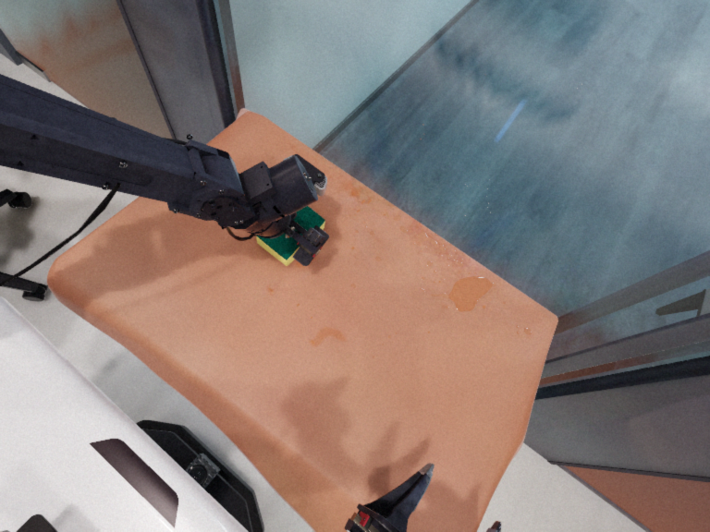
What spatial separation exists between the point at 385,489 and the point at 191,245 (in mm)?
492

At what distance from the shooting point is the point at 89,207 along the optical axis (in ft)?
4.55

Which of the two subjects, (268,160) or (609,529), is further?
(609,529)

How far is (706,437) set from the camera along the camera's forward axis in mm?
684

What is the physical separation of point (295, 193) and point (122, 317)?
1.182 ft

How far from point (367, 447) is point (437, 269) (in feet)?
1.07

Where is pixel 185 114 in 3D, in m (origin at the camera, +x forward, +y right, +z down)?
(0.988, -0.439, -0.391)

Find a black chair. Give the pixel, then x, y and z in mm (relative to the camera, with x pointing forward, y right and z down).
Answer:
(35, 290), at (1179, -986, 76)

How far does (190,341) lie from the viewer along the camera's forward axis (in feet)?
1.93

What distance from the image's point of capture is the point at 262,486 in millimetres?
1118

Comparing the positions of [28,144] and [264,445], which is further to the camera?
[264,445]

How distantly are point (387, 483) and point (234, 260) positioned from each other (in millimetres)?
423

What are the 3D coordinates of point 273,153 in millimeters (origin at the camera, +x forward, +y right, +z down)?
(751, -161, -221)

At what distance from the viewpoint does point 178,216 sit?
2.192ft

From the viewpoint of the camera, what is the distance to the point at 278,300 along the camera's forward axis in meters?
0.64

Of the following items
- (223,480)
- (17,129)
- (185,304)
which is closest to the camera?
(17,129)

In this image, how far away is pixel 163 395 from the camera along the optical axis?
1.18 metres

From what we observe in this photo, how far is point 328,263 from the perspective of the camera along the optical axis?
0.68 metres
